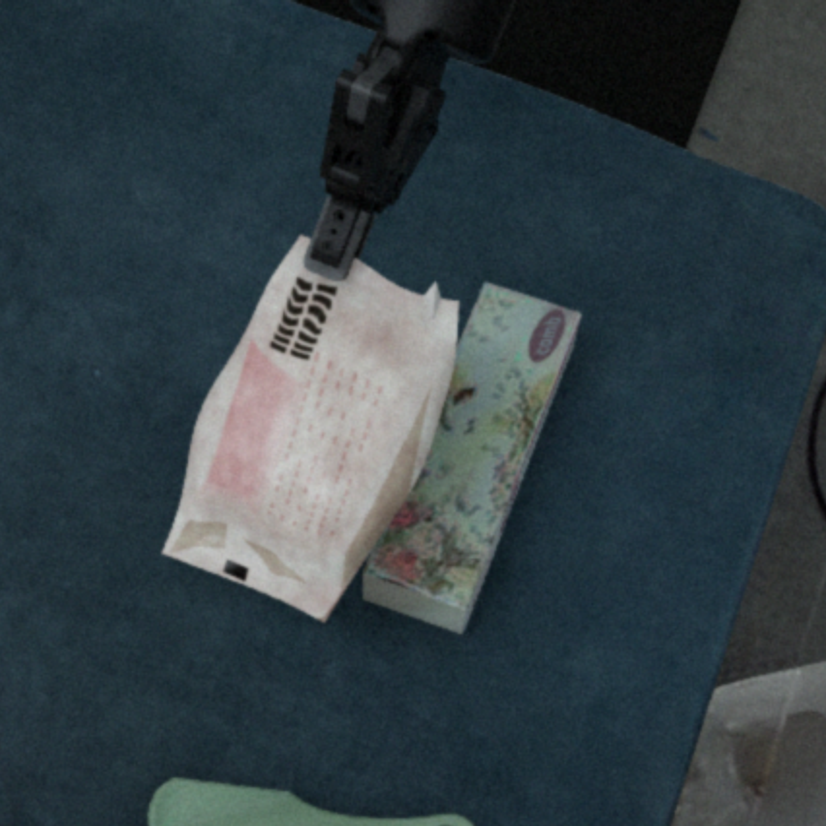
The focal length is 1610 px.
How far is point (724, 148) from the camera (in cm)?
196.9
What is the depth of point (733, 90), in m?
2.007
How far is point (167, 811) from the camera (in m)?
0.800
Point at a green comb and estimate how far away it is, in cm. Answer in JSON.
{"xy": [239, 809], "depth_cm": 81.0}
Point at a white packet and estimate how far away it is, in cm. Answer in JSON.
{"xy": [359, 429], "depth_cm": 78.0}
